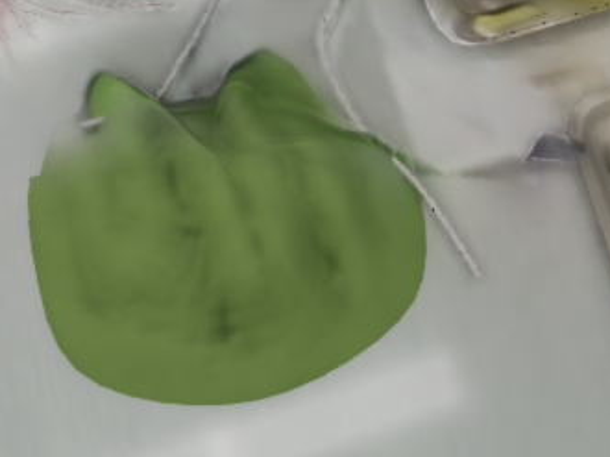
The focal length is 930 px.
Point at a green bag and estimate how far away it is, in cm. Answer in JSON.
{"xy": [170, 198], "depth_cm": 66.2}
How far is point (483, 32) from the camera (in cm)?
71.8
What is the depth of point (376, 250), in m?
0.682
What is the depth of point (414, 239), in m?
0.698
